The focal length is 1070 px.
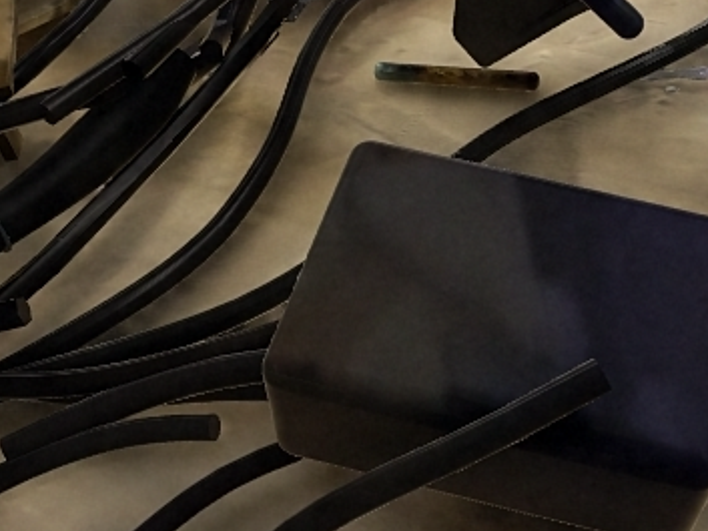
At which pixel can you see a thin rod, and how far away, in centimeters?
[454,77], 28.1 centimeters

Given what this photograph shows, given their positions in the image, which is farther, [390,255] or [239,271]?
[239,271]

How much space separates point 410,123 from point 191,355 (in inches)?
3.82

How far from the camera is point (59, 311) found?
0.249 metres

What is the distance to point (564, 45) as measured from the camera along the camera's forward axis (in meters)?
0.290

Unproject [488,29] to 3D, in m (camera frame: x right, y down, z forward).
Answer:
(0.032, -0.056, 0.252)

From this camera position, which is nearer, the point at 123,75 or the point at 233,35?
the point at 123,75

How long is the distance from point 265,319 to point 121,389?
0.113ft

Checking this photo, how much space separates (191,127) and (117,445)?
0.271 feet

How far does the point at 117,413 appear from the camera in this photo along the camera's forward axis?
209 millimetres

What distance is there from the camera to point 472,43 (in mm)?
256

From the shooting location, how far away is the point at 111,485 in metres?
0.204

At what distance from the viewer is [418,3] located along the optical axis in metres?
0.328

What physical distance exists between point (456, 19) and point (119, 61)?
0.077 meters

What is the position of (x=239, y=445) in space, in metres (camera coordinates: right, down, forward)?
(-0.021, 0.034, 0.204)

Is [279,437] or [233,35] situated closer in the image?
[279,437]

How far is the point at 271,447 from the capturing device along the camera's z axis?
19.2 centimetres

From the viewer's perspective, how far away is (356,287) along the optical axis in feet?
0.534
